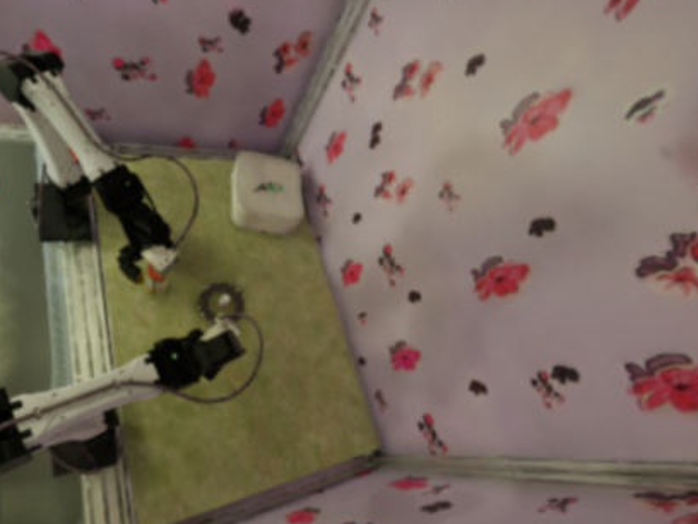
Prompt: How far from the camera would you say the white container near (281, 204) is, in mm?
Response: 1179

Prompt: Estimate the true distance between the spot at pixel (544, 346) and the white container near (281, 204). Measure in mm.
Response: 843

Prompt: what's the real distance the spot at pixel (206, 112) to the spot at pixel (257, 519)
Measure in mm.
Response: 1253

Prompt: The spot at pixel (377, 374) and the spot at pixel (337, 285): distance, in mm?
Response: 342

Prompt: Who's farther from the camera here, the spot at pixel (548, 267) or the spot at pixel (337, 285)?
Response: spot at pixel (337, 285)

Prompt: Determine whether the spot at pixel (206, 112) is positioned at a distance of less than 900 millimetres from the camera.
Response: no

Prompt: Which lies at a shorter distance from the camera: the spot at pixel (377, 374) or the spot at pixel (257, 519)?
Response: spot at pixel (257, 519)

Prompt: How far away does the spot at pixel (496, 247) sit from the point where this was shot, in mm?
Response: 782

